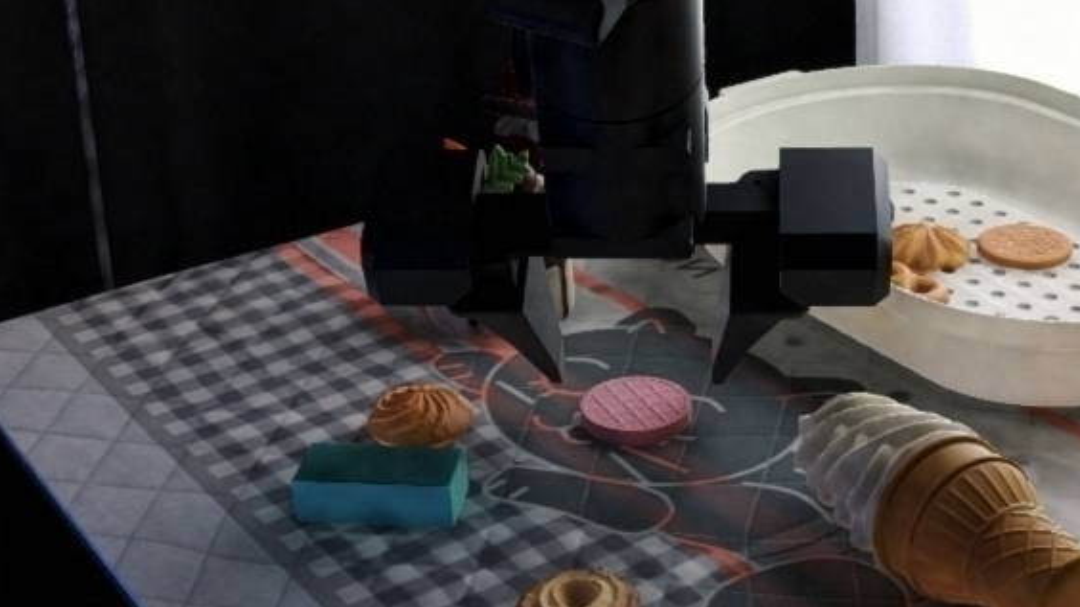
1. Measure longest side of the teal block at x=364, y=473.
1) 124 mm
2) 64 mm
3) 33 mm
2
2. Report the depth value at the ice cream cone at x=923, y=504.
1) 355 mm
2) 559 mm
2
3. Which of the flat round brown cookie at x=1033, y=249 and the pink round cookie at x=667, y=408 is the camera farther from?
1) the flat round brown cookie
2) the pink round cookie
1
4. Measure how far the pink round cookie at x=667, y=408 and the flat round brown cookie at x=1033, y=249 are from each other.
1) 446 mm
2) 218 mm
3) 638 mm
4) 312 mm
2
